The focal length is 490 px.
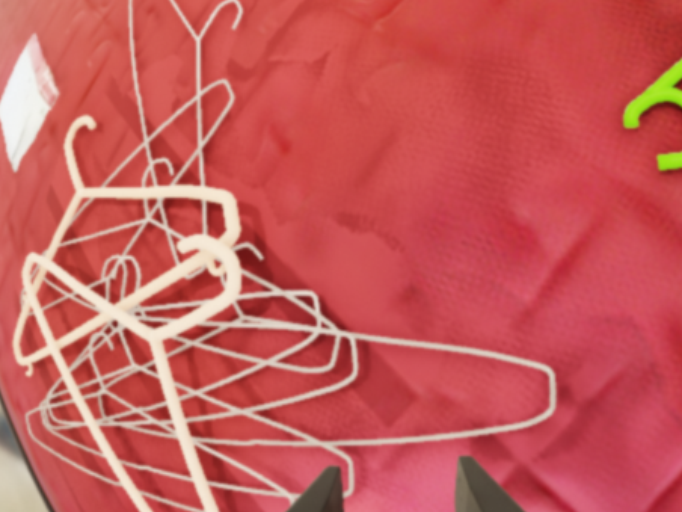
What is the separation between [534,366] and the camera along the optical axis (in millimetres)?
221

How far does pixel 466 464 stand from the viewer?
9.2 centimetres

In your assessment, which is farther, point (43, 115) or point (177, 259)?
point (43, 115)

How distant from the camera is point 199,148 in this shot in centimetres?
35.2

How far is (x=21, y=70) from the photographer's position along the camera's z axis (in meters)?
0.60

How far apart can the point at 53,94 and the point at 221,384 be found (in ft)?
1.46

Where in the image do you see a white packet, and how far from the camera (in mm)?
(21, 103), 579 mm

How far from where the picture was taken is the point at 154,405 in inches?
13.82

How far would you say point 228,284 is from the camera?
27.9cm

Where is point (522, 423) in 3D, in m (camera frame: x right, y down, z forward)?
(0.088, 0.083, 0.220)

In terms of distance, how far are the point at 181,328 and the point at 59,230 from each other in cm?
22.9

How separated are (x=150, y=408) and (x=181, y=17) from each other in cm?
33.4

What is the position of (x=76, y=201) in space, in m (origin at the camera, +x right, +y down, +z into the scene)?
(-0.253, -0.051, 0.421)

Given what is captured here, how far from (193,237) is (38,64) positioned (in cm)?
49.9

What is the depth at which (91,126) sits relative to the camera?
17.06 inches

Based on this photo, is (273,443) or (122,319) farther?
(122,319)

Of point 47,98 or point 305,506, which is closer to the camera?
point 305,506

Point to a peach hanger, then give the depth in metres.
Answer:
[199, 479], 0.297 metres

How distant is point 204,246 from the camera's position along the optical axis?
290 mm
